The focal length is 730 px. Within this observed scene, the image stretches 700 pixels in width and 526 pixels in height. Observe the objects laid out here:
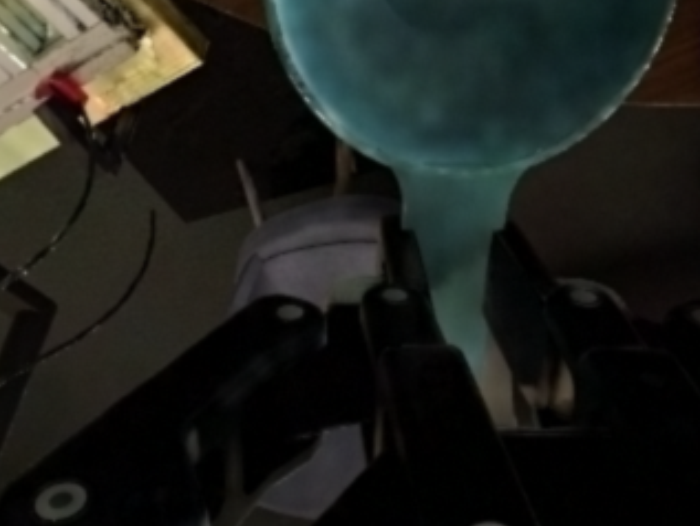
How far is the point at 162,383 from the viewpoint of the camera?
0.102m

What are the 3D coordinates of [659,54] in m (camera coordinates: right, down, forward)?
(0.119, -0.081, 0.277)

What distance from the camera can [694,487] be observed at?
0.269 feet

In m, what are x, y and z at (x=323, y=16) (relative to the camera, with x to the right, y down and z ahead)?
(-0.006, -0.057, 0.160)

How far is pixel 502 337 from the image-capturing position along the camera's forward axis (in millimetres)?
154

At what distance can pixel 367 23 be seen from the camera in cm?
16.6

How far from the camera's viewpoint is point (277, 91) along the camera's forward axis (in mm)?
1666

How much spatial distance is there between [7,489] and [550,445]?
2.59 inches

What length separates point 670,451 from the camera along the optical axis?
0.087 m

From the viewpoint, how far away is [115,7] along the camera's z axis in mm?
545

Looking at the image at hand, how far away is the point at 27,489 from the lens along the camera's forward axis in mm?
84

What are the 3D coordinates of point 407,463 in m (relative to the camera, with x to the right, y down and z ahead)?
(0.006, 0.022, 0.086)

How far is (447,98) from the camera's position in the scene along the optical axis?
0.560ft
